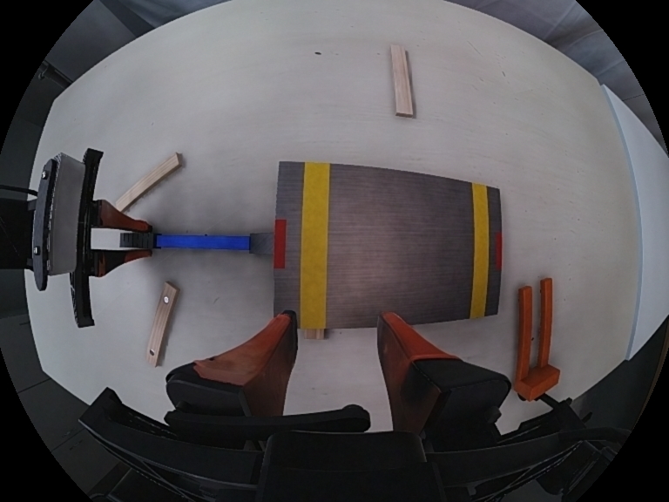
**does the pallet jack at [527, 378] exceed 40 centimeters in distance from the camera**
No

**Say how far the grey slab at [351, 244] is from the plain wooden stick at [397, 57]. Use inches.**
About 9.0 inches, straight-line.

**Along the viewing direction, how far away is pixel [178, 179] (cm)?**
I'd estimate 21.0 centimeters.

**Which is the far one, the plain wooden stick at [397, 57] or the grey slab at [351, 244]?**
The plain wooden stick.

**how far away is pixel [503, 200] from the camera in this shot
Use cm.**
Roughly 21.1 centimeters from the viewpoint.

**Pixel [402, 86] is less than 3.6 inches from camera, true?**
No

